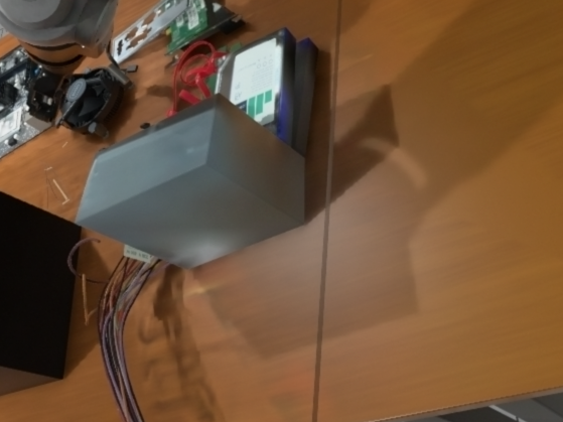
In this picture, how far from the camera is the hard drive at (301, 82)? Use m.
About 0.703m
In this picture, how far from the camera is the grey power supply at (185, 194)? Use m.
About 0.578m
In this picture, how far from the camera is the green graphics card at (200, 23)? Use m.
About 0.838m
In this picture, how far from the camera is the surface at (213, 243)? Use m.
About 0.671m
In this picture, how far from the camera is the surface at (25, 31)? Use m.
About 0.572m
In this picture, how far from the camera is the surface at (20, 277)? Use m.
About 0.753m
